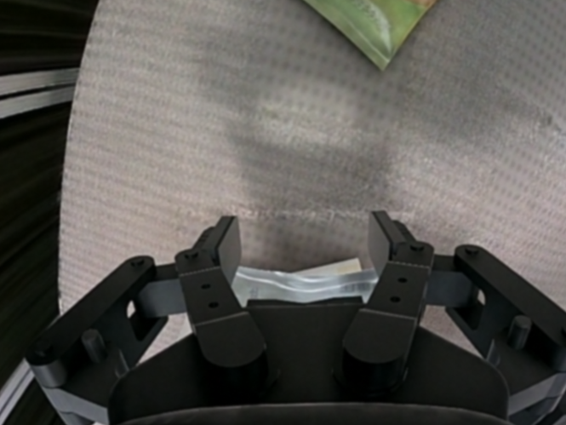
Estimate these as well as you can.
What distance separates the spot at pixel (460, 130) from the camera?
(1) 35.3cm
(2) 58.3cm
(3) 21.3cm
3
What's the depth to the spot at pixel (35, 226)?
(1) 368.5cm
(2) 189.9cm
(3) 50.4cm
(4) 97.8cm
3
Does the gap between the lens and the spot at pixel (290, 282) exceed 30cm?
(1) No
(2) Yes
1
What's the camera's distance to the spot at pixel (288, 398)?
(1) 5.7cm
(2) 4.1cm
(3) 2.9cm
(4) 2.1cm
1
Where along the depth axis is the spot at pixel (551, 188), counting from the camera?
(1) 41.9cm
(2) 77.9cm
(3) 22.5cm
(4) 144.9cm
3
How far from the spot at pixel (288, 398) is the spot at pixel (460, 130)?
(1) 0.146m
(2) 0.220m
2
